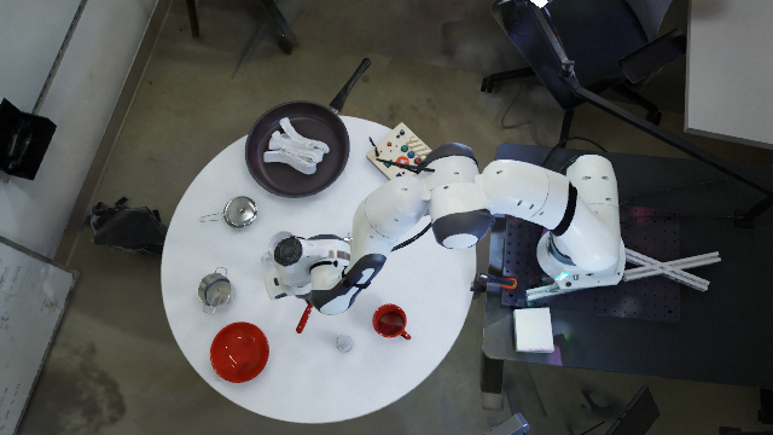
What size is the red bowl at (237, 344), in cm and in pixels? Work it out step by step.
Real span ≈ 16.5 cm
Opposite edges: (239, 321), (239, 383)
Span in the image = 383 − 321 = 62 px
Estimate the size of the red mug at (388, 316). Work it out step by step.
Real span ≈ 10.1 cm
Opposite edges: (385, 304), (394, 339)
Span in the image = √((394 − 385)² + (339 − 304)²) = 36 px
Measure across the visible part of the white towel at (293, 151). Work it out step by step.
Real span ≈ 15.7 cm
Opposite edges: (271, 136), (315, 165)
Span in the image = √((315 − 271)² + (165 − 136)²) = 53 px
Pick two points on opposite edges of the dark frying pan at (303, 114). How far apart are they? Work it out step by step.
Real span ≈ 25.6 cm
Opposite edges: (301, 100), (340, 173)
Span in the image = √((340 − 301)² + (173 − 100)²) = 83 px
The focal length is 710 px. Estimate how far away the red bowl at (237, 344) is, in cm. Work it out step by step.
Distance from the camera = focal length × real span ÷ span in the image = 710 × 16.5 ÷ 62 = 189.0 cm
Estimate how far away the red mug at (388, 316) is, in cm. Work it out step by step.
Distance from the camera = focal length × real span ÷ span in the image = 710 × 10.1 ÷ 36 = 199.2 cm
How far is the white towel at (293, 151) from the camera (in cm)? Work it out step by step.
Distance from the camera = focal length × real span ÷ span in the image = 710 × 15.7 ÷ 53 = 210.3 cm
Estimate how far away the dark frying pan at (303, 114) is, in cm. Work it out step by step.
Distance from the camera = focal length × real span ÷ span in the image = 710 × 25.6 ÷ 83 = 219.0 cm
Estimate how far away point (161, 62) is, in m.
3.125
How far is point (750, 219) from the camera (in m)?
1.867
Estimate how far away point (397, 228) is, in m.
1.418
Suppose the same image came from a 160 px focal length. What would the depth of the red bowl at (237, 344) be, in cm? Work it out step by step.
Distance from the camera = focal length × real span ÷ span in the image = 160 × 16.5 ÷ 62 = 42.6 cm
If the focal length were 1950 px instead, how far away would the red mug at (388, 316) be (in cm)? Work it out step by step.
Distance from the camera = focal length × real span ÷ span in the image = 1950 × 10.1 ÷ 36 = 547.1 cm
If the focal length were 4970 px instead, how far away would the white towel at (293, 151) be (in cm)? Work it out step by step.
Distance from the camera = focal length × real span ÷ span in the image = 4970 × 15.7 ÷ 53 = 1472.2 cm
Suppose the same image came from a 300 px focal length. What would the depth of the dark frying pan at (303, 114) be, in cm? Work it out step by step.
Distance from the camera = focal length × real span ÷ span in the image = 300 × 25.6 ÷ 83 = 92.5 cm
